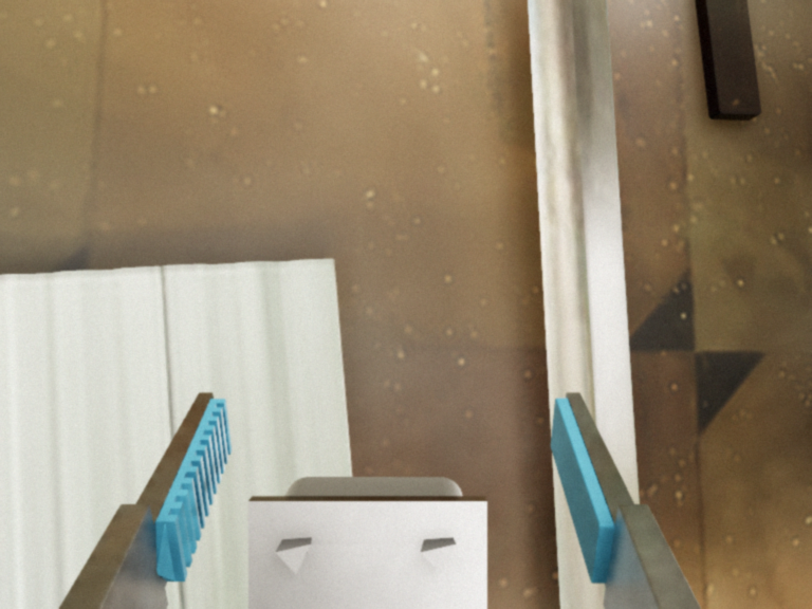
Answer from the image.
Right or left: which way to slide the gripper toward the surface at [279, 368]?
left
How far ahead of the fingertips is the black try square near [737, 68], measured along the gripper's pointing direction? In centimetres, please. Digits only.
26.8
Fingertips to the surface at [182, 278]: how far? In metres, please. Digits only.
0.142
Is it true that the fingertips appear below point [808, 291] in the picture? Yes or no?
Yes.
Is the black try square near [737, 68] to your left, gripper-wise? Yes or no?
No.
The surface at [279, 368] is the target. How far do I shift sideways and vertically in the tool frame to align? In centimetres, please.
4.8 to the left, 4.2 down
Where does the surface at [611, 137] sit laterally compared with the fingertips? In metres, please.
0.105 to the right
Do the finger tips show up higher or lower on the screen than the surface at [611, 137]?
Lower.
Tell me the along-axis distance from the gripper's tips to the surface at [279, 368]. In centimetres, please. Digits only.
10.1
